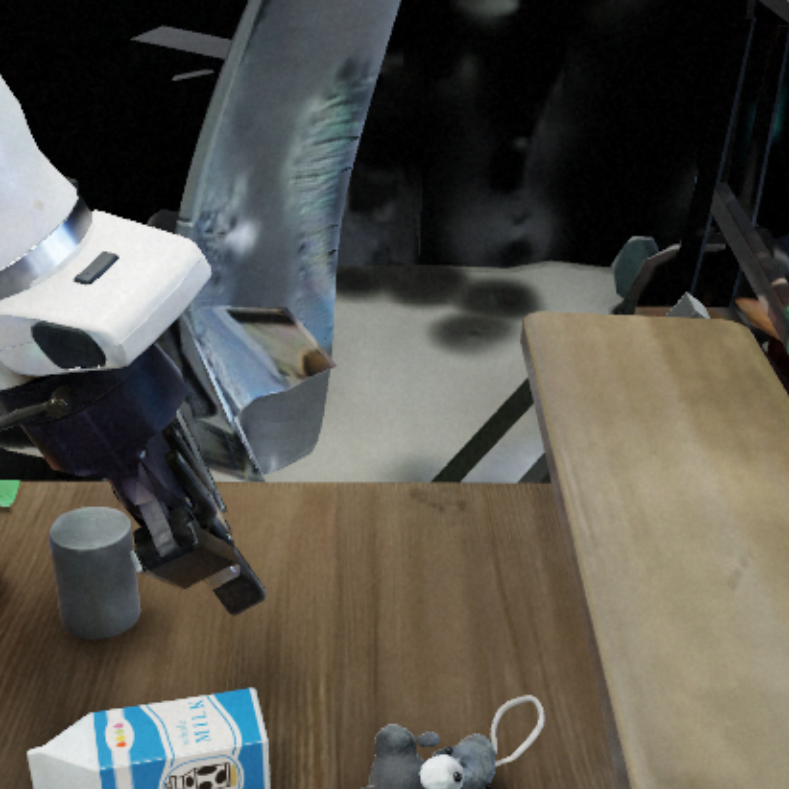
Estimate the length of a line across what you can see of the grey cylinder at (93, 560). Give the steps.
Real size ≈ 7.4 cm
Edge pixels: (87, 506), (102, 638)
Apparent size = √((102 - 87)² + (638 - 506)²) = 133 px
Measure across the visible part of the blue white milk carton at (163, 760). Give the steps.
Real size ≈ 11.0 cm
Edge pixels: (32, 784), (268, 741)
Apparent size = √((268 - 32)² + (784 - 741)²) = 240 px
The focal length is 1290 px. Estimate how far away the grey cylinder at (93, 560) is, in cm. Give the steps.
Depth = focal length · real size / apparent size = 1290 · 7.4 / 133 = 71.8 cm
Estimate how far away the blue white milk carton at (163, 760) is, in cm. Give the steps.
Depth = focal length · real size / apparent size = 1290 · 11.0 / 240 = 59.1 cm
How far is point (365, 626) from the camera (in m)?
0.741
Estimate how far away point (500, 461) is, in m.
2.315
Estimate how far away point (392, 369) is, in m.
2.602
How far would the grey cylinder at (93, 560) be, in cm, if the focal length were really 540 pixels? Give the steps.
Depth = focal length · real size / apparent size = 540 · 7.4 / 133 = 30.0 cm
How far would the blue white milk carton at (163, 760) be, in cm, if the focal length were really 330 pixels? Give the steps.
Depth = focal length · real size / apparent size = 330 · 11.0 / 240 = 15.1 cm
